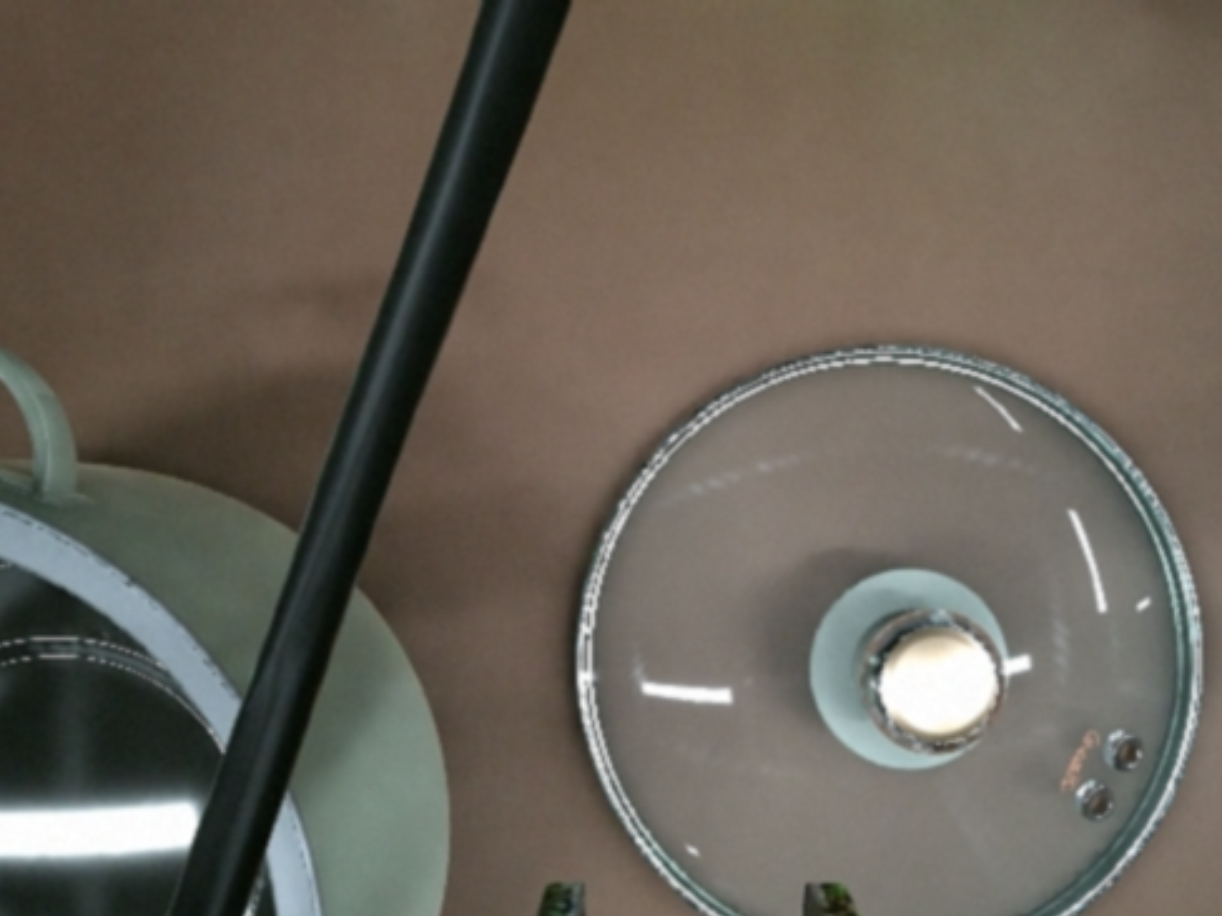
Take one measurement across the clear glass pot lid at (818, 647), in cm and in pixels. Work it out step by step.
Physical size: about 23.6 cm
Endpoints: (579, 609), (1199, 709)
Size in the image = sqrt((1199 - 579)^2 + (709 - 609)^2) = 628 px
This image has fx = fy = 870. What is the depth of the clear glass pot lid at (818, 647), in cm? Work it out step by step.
Distance from the camera = focal length * physical size / size in the image = 870 * 23.6 / 628 = 32.7 cm
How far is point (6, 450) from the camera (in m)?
0.335
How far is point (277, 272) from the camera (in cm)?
33.8
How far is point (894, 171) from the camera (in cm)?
34.4
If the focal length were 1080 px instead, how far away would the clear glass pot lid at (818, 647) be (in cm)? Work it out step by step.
Distance from the camera = focal length * physical size / size in the image = 1080 * 23.6 / 628 = 40.6 cm
